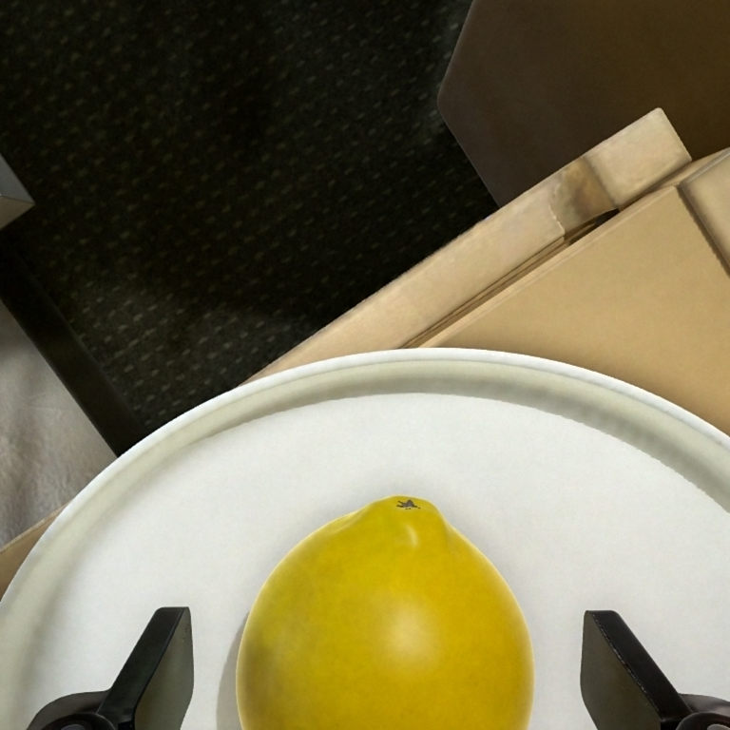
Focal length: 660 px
Query: Whether the spot at [473, 346] is to the gripper's right. Reply YES or NO.
Result: YES
Query: In which lateral direction, left or right, does the spot at [159, 480] sit relative to the gripper? Use a full sentence.
Result: With the gripper as reference, the spot at [159, 480] sits to the left.
Query: fingers -> the spot at [657, 426]: lateral, vertical, depth, in m? Roughly is fine. Use a full sentence.
Result: The end effector reaches the spot at [657, 426] with its fingertips after moving 0.07 metres right, 0.04 metres up and 0.02 metres forward.
Query: Is the spot at [473, 346] still farther away than 0.05 metres along the line the tool tip is pointing? Reply YES or NO.
Result: NO
Query: State the up/down offset of the spot at [473, 346] from the gripper's pointing line in the gripper's own frame. Report lengths in m. Roughly is fine. Use a full sentence.
Result: In the tool frame, the up-or-down offset from the tool line to the spot at [473, 346] is 0.06 metres up.
Query: Along the line the hand is pointing, how far ahead of the fingertips does the spot at [159, 480] lie, in m? Roughly is fine. Use a full sentence.
Result: Only counting the approach direction, the spot at [159, 480] is forward of the fingertip plane by 0.03 metres.
